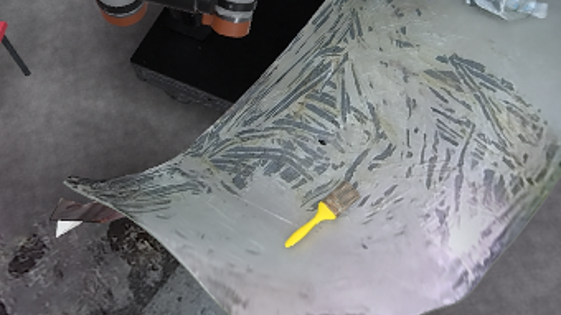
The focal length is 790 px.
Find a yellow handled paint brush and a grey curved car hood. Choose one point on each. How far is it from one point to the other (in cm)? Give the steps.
Yellow handled paint brush: at (340, 195), depth: about 181.6 cm
Grey curved car hood: at (441, 136), depth: about 184.6 cm
Offset across the image: about 27.6 cm
Depth offset = 184.6 - 181.6 = 3.0 cm
Distance = sqrt(offset across the image^2 + depth offset^2) = sqrt(27.6^2 + 3.0^2) = 27.8 cm
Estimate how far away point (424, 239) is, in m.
1.744
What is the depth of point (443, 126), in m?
1.858
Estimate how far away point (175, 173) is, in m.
1.958
